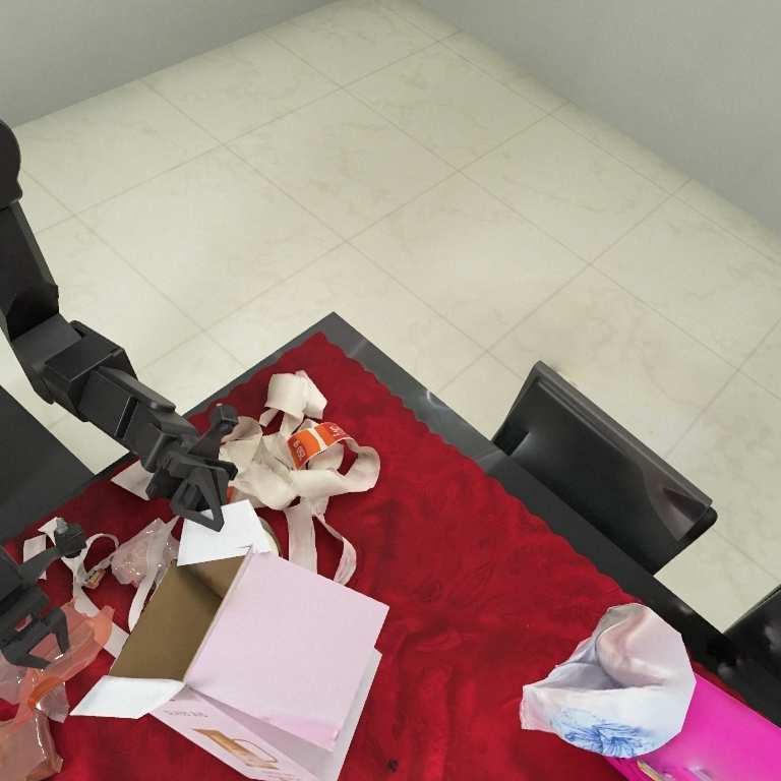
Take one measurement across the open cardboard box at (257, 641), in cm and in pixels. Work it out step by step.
Physical size ≈ 28.8 cm
Edges: (147, 602), (372, 683)
Size in pixels = √((372 - 147)² + (683 - 602)²) = 239 px
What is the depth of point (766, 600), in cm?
124.7
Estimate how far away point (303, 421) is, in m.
1.364
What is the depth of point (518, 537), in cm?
130.8
